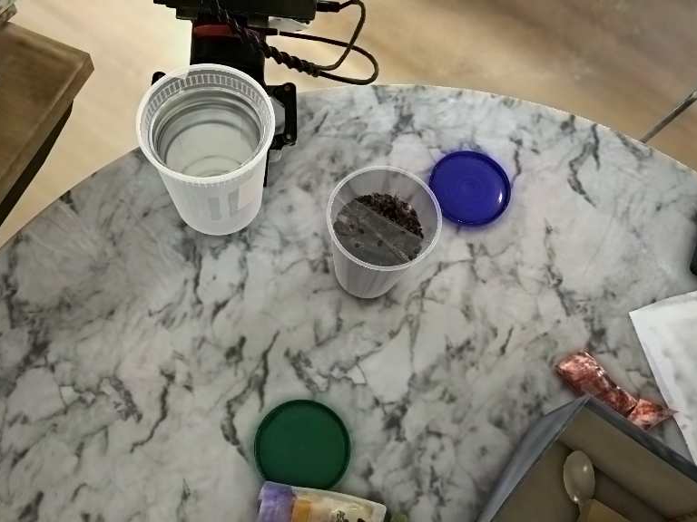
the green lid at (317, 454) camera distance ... 66 cm
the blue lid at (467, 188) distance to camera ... 78 cm
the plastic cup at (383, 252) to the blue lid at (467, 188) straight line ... 20 cm
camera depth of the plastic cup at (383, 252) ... 62 cm
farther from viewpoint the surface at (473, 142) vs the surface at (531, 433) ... the surface at (473, 142)
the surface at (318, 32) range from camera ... 177 cm
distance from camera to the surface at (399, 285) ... 74 cm
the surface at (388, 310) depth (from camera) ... 73 cm
